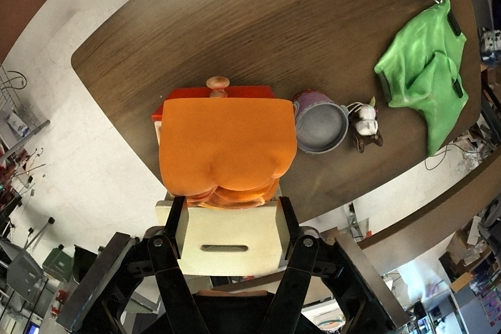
Centering the claw on the green cloth at x=441, y=40 means moving it 312 millimetres right and 148 millimetres up.
Centering the claw on the spot at x=239, y=20 means moving it 9 millimetres right and 130 millimetres up.
Centering the claw on the spot at x=102, y=49 means moving it 169 millimetres left and 107 millimetres up.
Projected onto the approach axis, the distance from the fingertips to the spot at x=239, y=20 comes to 150 millimetres.
